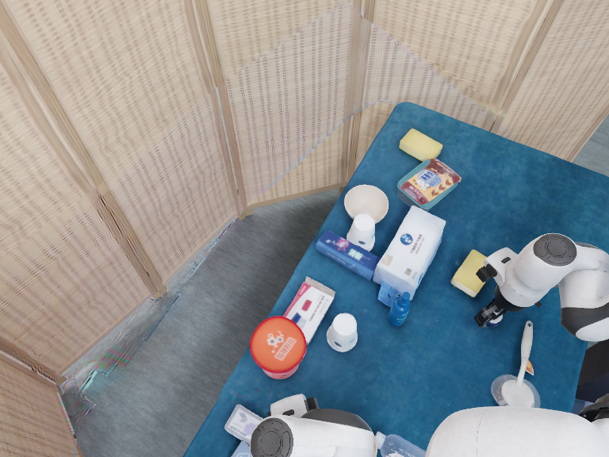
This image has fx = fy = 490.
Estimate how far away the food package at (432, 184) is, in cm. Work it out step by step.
Real size ~ 8.3 cm
Opposite edges: (420, 171), (440, 193)
Apparent size = sqrt((440 - 420)**2 + (193 - 171)**2) = 30 px
Depth = focal length * real size / apparent size = 490 * 8.3 / 30 = 135.6 cm
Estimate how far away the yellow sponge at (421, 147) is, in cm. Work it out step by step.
Real size ~ 11.5 cm
Opposite edges: (403, 137), (437, 156)
Apparent size = sqrt((437 - 403)**2 + (156 - 137)**2) = 39 px
Depth = focal length * real size / apparent size = 490 * 11.5 / 39 = 144.5 cm
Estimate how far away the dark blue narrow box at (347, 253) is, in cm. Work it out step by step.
Real size ~ 6.3 cm
Opposite edges: (341, 264), (353, 243)
Apparent size = sqrt((353 - 341)**2 + (264 - 243)**2) = 24 px
Depth = focal length * real size / apparent size = 490 * 6.3 / 24 = 128.6 cm
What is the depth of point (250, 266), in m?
2.104
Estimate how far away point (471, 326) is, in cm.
118.8
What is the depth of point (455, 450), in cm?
55.1
